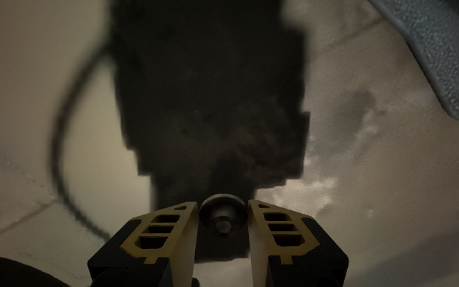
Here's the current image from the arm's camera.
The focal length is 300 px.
The real-world width of the dark cylinder is close to 22 millimetres.
